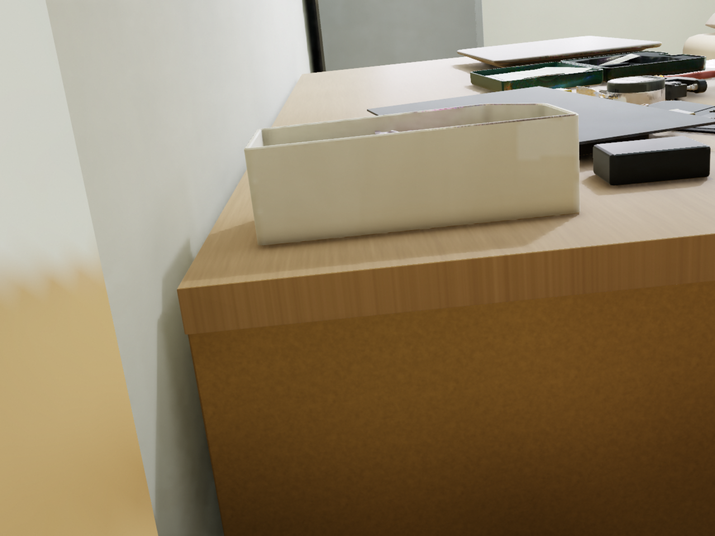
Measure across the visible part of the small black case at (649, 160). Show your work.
Physical size ≈ 7.1 cm
Edge pixels: (593, 166), (710, 155)
Apparent size = √((710 - 593)² + (166 - 155)²) = 118 px
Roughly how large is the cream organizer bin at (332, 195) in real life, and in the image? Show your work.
Physical size ≈ 18.3 cm
Edge pixels: (249, 187), (579, 153)
Apparent size = √((579 - 249)² + (187 - 153)²) = 332 px
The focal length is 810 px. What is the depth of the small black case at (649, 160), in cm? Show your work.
Depth = focal length × physical size / apparent size = 810 × 7.1 / 118 = 48.7 cm
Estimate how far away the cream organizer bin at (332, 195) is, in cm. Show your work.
Depth = focal length × physical size / apparent size = 810 × 18.3 / 332 = 44.6 cm
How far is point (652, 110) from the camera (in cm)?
65.9
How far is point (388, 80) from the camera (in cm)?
135.0
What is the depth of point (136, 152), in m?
0.390
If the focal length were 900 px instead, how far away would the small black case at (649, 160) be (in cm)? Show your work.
Depth = focal length × physical size / apparent size = 900 × 7.1 / 118 = 54.2 cm
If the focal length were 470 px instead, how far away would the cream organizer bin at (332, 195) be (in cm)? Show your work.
Depth = focal length × physical size / apparent size = 470 × 18.3 / 332 = 25.9 cm
